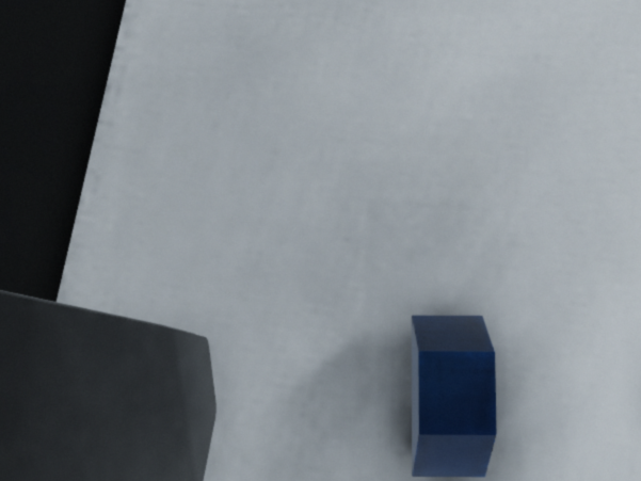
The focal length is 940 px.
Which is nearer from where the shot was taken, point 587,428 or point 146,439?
point 146,439

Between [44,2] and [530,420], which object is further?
[44,2]

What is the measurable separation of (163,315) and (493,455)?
52 mm

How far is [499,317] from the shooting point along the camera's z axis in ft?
0.451

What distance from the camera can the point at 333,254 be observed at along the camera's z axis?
14.1cm

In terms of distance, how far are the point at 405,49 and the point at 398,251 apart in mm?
32

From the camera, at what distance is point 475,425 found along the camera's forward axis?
0.357 feet

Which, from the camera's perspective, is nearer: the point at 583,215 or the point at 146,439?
the point at 146,439

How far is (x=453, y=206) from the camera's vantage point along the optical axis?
141 mm

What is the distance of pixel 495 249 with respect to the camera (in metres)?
0.139

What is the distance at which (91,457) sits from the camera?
68mm

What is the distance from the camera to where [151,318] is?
0.461ft

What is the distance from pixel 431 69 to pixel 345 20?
1.6 centimetres

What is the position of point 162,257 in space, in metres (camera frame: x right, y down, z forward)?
(-0.023, 0.003, 0.142)

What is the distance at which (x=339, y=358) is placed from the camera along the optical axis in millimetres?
138

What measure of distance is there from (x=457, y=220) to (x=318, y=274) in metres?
0.022

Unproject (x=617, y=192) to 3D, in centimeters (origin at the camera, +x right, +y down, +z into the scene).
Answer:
(4.5, -0.7, 14.0)
